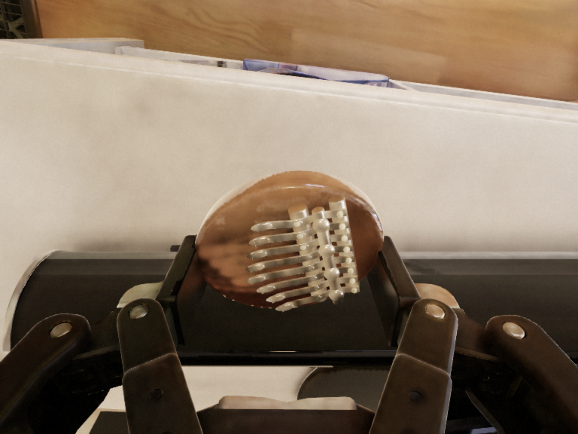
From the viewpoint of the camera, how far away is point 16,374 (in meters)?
0.073

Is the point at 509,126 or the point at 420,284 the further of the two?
the point at 509,126

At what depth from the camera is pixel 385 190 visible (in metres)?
0.239

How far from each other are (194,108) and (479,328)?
0.192 meters

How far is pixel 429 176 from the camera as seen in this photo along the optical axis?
0.234 metres

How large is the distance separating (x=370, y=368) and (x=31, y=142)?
0.337 meters

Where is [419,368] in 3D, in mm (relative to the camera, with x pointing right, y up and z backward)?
(28, -32, -70)

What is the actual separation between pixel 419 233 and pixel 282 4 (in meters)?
0.668

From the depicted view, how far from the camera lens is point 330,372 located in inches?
12.76

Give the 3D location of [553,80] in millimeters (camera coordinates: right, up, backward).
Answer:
(634, 328, -786)

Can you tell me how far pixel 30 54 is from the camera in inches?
7.67

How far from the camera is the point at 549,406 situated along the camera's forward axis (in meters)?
0.071

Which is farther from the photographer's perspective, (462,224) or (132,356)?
(462,224)

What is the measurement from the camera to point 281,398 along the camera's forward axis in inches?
14.05

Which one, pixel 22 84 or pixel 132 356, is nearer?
pixel 132 356

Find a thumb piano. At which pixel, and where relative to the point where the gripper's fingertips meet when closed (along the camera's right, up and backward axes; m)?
[308, 217], offset (0.007, 0.012, 0.036)

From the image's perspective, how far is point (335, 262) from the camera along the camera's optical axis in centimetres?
11.2

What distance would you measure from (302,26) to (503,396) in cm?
80.0
